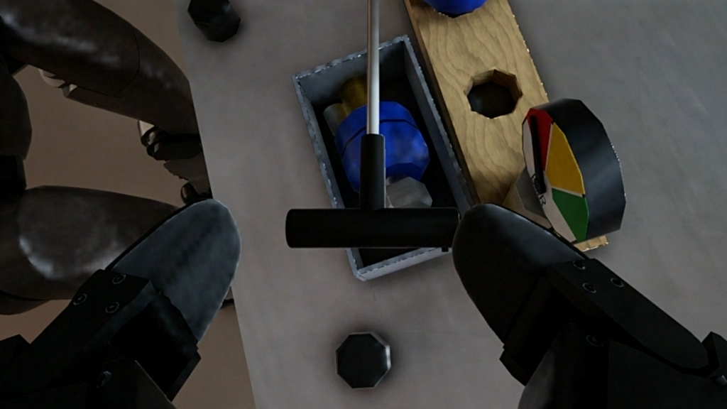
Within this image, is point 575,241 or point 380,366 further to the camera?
point 380,366

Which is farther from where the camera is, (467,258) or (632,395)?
(467,258)

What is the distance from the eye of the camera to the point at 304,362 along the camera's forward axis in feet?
0.894

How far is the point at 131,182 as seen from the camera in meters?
1.142

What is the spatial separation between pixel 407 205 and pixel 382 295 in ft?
0.229

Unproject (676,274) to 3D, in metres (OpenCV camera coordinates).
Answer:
(0.172, 0.038, 0.258)

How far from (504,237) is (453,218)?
0.177ft

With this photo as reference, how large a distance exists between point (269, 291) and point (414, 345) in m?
0.092

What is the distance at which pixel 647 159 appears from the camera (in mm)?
274

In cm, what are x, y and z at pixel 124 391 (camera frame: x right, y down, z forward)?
(-3.8, 3.0, 7.4)

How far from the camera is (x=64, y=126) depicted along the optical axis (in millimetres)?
1202

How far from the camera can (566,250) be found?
97mm

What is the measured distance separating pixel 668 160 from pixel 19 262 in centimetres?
44.4

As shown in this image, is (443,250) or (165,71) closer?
(443,250)

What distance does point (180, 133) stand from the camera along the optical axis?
0.697m

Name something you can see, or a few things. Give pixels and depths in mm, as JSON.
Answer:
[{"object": "gauge", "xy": [557, 149], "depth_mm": 185}, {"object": "dust cap", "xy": [226, 18], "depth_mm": 311}]

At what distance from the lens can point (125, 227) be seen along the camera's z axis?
0.422m

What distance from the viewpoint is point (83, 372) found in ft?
0.260
